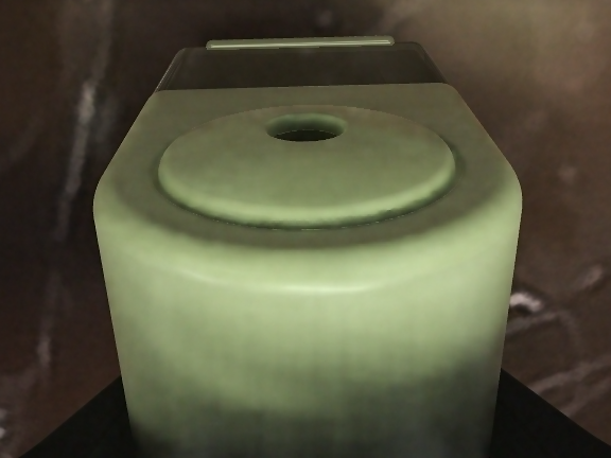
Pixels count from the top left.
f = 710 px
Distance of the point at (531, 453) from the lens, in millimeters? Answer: 80
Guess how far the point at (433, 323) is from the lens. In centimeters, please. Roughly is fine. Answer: 6
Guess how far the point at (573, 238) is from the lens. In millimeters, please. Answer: 179
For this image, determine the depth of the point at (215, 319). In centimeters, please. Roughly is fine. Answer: 6
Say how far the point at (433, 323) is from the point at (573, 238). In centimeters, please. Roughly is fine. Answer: 13
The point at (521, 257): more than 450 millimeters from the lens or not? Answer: no
